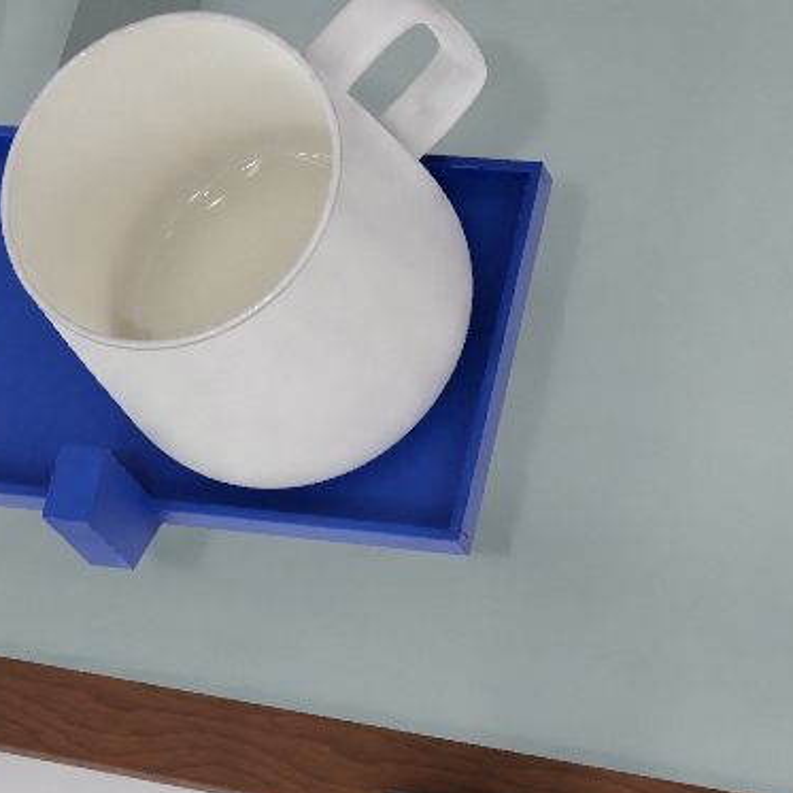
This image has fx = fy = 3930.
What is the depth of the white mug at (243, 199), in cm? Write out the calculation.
True size ~ 11.5 cm
Endpoints: (243, 17), (243, 486)
Apparent size = 486 - 17 = 469 px
Distance = focal length * true size / apparent size = 3930 * 11.5 / 469 = 96.4 cm
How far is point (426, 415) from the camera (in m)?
0.950
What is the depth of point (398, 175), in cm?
91.1
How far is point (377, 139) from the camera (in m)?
0.906
